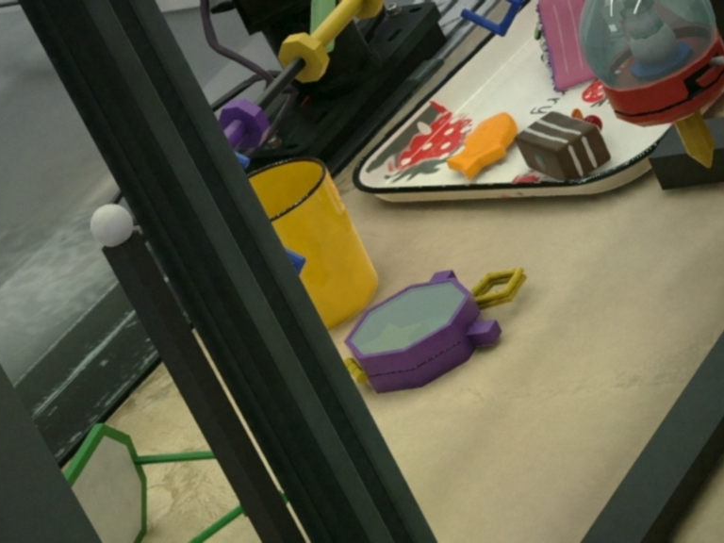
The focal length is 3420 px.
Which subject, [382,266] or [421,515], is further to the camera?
[382,266]

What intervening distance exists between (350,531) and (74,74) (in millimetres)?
196

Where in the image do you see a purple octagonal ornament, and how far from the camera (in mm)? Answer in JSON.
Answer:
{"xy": [419, 342], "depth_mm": 2043}

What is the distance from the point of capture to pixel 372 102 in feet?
8.024

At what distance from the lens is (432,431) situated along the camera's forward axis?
6.561 ft

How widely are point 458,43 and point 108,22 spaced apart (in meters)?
1.377

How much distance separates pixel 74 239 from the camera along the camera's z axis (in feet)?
8.191

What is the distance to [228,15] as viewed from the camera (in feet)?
9.075

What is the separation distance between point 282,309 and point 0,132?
1593 millimetres

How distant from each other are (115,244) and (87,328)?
74.1cm

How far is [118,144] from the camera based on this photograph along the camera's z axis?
1.163 m

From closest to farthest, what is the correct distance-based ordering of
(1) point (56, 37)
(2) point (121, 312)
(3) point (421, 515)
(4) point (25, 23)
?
(1) point (56, 37) < (3) point (421, 515) < (2) point (121, 312) < (4) point (25, 23)

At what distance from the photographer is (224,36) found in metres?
2.728

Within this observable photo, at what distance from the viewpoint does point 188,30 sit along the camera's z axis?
2778 mm

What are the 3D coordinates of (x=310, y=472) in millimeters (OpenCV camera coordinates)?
(-18, 72, 1225)

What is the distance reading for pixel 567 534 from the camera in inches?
72.06

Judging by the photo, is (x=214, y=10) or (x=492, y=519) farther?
(x=214, y=10)

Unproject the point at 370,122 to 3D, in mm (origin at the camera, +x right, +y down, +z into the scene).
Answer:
(6, -106, 2435)

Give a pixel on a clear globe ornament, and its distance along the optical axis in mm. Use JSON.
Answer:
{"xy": [666, 51], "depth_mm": 1948}
